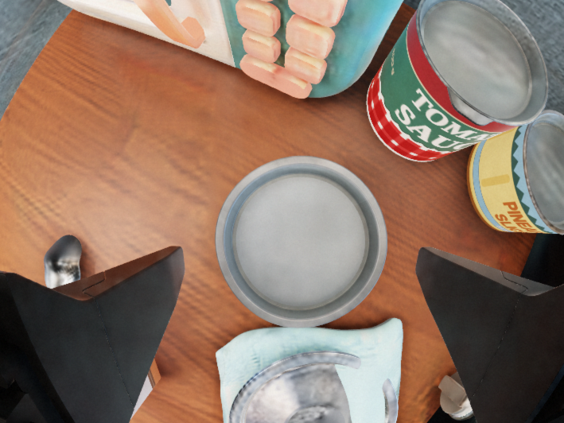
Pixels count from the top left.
fingertip advance needed to reach the tomato sauce can seen at (468,57): 16mm
pre-approach end effector alignment for the tomato sauce can seen at (468,57): 67mm right, then 80mm up
fingertip plane to pixel (263,409): 14mm
tool tip to pixel (269,273) along axis: 11mm
Up/down to aim the gripper at pixel (309,291) (camera frame): Down
shift to point the fingers at pixel (263,409): 14mm left, then 103mm down
pixel (309,291) ahead of fingertips along the tool axis: 8mm
